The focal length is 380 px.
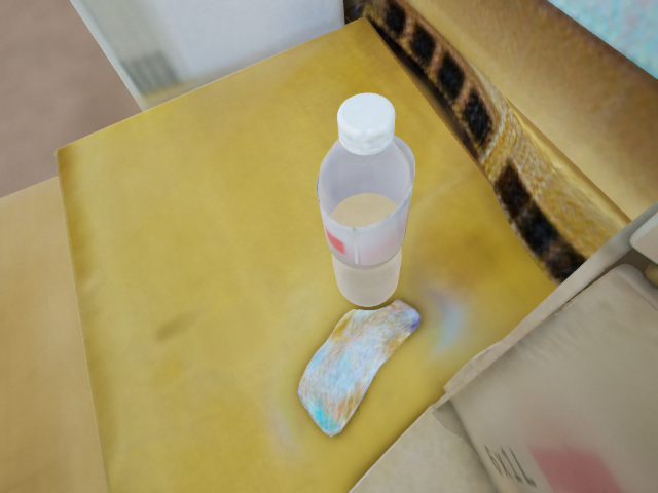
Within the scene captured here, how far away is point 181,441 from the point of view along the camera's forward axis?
35.0 cm

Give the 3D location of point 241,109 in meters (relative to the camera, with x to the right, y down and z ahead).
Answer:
(-0.125, -0.195, 0.547)

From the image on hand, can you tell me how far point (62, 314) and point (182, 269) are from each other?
0.618ft

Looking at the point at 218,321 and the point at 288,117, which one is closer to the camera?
the point at 218,321

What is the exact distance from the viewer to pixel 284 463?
1.095 ft

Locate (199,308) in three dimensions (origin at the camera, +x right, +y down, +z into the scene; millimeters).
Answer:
(-137, 66, 410)

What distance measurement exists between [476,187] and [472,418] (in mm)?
266

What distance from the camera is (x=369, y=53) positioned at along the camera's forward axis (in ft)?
1.888

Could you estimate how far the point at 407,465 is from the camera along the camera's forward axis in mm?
315

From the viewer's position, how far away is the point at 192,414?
1.181 ft

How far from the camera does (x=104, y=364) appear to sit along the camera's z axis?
391 millimetres

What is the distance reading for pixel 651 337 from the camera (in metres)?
0.083

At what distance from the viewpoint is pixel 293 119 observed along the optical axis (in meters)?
0.527

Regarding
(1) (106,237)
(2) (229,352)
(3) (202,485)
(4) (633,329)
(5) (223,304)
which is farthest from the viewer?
(1) (106,237)

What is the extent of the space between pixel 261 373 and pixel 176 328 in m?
0.106

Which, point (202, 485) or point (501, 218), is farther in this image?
point (501, 218)

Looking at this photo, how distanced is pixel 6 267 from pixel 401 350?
0.540 m
